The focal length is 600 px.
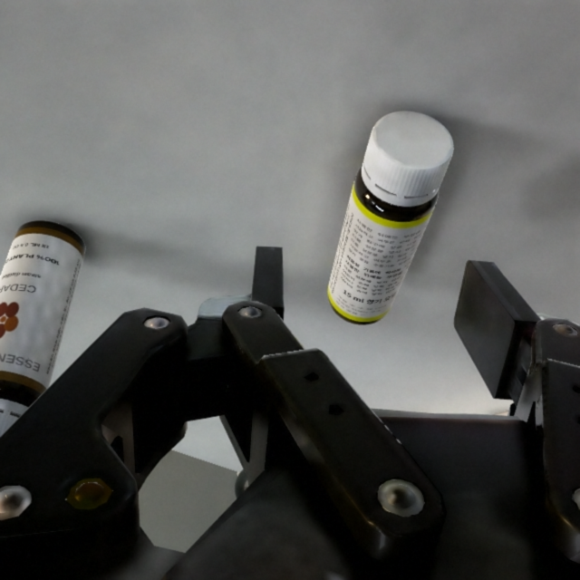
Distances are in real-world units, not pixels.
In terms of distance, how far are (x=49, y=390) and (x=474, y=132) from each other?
0.419ft

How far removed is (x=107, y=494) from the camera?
0.076 m

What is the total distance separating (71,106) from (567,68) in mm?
128

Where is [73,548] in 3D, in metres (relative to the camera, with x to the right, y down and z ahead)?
(-0.026, 0.032, 0.073)

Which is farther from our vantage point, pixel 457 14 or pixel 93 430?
pixel 457 14

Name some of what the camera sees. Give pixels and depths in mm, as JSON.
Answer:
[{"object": "white bottle", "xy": [383, 227], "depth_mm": 164}]

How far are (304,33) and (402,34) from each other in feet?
0.075

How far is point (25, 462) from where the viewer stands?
8.0 cm

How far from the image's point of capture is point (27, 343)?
0.590 feet

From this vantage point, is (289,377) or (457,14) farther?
(457,14)

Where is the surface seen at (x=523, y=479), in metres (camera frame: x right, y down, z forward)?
(0.034, 0.028, 0.087)

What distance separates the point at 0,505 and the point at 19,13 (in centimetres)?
11.6

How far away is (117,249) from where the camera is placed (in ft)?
0.713

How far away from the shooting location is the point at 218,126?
16.6 cm

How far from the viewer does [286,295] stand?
240 mm

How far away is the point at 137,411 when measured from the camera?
120 mm

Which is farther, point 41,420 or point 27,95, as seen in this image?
point 27,95

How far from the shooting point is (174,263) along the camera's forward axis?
8.79 inches
